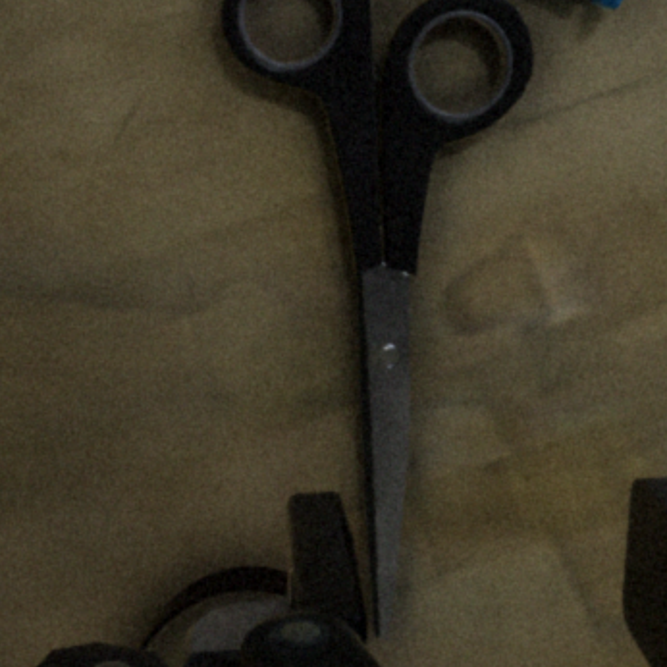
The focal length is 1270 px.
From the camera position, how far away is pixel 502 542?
0.959 feet

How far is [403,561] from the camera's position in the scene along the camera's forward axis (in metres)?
0.292

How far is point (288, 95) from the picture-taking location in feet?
0.863

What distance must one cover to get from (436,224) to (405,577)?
0.082m

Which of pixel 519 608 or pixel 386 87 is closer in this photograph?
pixel 386 87

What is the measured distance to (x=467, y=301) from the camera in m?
0.277

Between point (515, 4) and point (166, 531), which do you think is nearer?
point (515, 4)

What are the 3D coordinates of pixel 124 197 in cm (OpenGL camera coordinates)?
(-4.4, 2.8, -26.5)

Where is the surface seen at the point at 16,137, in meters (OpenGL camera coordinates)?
(-0.065, 0.040, -0.260)

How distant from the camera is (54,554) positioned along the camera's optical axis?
28.4 centimetres

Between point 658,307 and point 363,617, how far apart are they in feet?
0.551

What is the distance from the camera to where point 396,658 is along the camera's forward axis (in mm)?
298

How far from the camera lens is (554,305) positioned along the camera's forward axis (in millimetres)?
279

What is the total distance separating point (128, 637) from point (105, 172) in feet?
0.354

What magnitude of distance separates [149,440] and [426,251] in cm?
7.3

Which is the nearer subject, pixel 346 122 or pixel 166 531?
pixel 346 122

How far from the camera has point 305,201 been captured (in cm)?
26.9
